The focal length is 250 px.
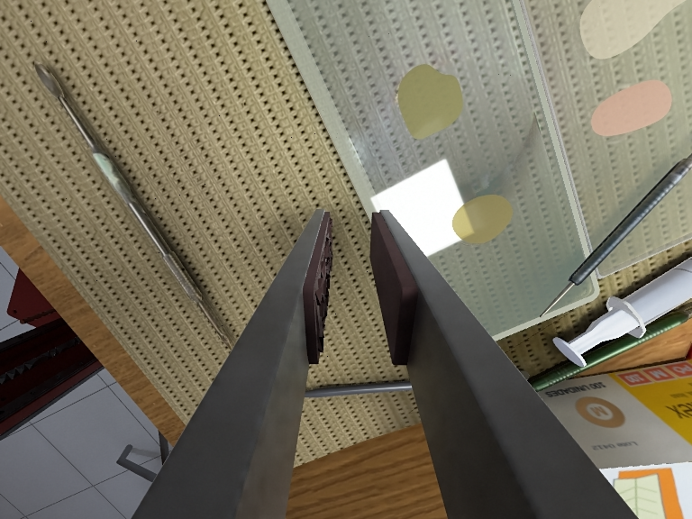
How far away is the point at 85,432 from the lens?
3.564 ft

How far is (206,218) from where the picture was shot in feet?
0.436

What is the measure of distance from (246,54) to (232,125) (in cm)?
3.2

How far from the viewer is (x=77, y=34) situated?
4.46 inches

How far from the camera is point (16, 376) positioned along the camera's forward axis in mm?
444

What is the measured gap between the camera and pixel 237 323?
14.7 cm

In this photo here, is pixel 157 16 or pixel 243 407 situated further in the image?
pixel 157 16

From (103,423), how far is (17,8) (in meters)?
1.570

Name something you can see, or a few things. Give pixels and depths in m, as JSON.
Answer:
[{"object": "white syringe", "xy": [680, 286], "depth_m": 0.128}]

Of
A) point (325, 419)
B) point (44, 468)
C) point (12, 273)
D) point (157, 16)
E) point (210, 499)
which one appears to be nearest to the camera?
point (210, 499)

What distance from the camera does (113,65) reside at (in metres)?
0.116

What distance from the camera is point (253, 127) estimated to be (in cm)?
12.3

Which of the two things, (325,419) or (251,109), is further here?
(325,419)

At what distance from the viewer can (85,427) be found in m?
1.081

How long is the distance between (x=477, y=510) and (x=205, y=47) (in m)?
0.172

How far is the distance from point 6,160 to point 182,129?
9.3 centimetres

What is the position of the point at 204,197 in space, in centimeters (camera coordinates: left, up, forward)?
(7.5, 3.3, 13.0)

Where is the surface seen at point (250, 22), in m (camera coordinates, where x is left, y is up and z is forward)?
(0.044, 0.109, 0.113)
